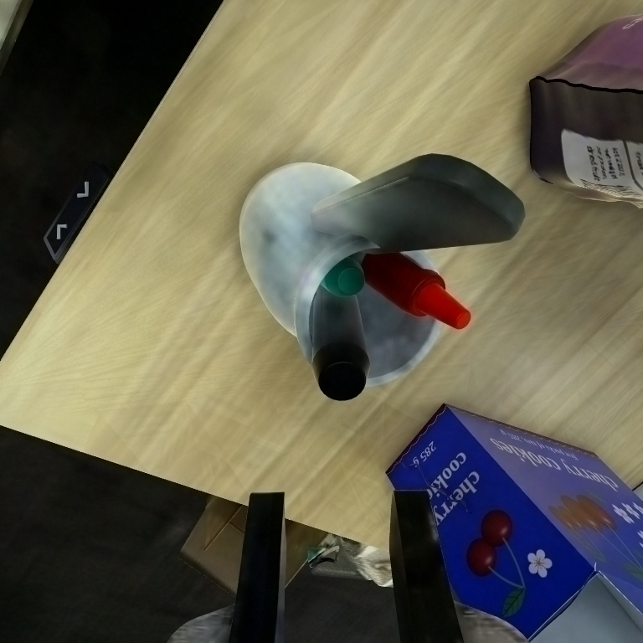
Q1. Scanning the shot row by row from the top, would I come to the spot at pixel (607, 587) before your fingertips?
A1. No.

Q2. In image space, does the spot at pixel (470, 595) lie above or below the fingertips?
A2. In the picture, the spot at pixel (470, 595) is below the fingertips.

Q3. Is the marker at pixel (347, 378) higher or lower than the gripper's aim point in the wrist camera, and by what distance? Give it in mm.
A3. The gripper's vertical error to the marker at pixel (347, 378), expressed in its own frame, is 15 millimeters up.

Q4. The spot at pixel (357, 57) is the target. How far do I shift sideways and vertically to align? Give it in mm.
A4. The sideways and vertical offset from the gripper's axis to the spot at pixel (357, 57) is 11 millimeters to the right and 94 millimeters up.

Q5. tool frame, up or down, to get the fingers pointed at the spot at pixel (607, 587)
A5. To aim directly at the spot at pixel (607, 587), the end effector must shift, in its own frame, down.

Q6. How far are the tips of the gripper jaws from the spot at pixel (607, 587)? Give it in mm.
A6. The distance from the fingertips to the spot at pixel (607, 587) is 352 millimeters.

